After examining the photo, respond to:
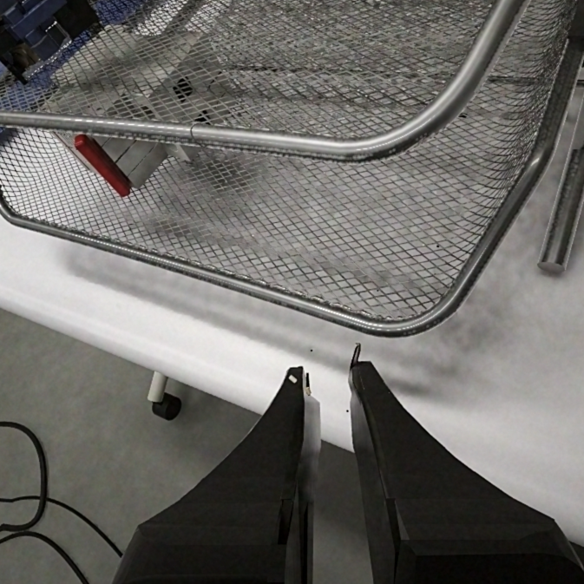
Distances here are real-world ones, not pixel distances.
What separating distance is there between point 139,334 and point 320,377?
99mm

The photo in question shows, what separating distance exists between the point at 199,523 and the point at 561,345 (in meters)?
0.14

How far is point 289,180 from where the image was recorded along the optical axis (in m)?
0.24

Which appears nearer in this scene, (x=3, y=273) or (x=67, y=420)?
(x=3, y=273)

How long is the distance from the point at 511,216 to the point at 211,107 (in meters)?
0.08

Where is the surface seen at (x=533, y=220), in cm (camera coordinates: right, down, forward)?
(10.1, -3.0, 18.2)

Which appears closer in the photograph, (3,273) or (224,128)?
(224,128)

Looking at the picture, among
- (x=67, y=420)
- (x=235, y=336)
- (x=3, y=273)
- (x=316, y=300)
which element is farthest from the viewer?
(x=67, y=420)

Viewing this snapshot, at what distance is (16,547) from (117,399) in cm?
37.7

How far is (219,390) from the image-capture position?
0.648ft

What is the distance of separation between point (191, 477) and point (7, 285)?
80.7 centimetres

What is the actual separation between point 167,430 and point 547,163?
1.06 m

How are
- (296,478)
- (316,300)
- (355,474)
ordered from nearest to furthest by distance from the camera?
(296,478), (316,300), (355,474)

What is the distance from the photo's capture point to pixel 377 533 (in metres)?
0.08

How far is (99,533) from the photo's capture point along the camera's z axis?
95.9cm

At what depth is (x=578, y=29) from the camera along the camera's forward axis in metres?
0.12

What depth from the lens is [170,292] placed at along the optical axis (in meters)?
0.23

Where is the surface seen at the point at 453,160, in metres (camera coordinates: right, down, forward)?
(0.078, -0.063, 0.211)

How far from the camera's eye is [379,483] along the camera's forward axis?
6.7 cm

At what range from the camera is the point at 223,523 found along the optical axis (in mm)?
57

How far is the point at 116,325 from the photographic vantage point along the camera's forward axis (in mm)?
228

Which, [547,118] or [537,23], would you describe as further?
[537,23]

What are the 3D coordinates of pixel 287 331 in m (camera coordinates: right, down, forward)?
(-0.002, 0.017, 0.192)
